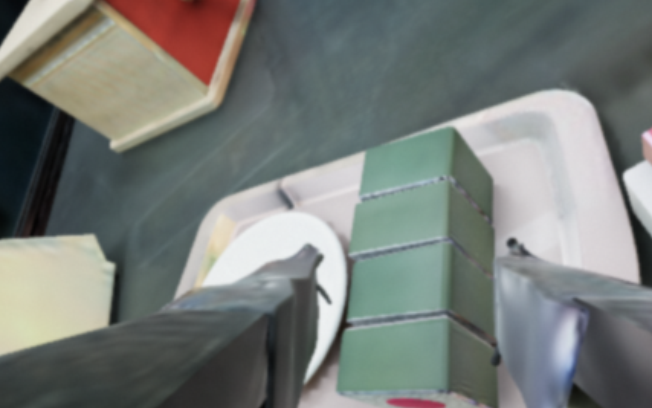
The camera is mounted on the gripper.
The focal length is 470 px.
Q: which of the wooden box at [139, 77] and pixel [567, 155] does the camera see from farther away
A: Of the wooden box at [139, 77] and pixel [567, 155], the one sitting further away is the wooden box at [139, 77].
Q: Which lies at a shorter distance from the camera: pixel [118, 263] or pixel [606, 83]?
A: Out of pixel [118, 263] and pixel [606, 83], closest to the camera is pixel [606, 83].
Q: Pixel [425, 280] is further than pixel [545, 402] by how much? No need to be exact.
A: Pixel [425, 280] is farther from the camera than pixel [545, 402] by 8 cm.
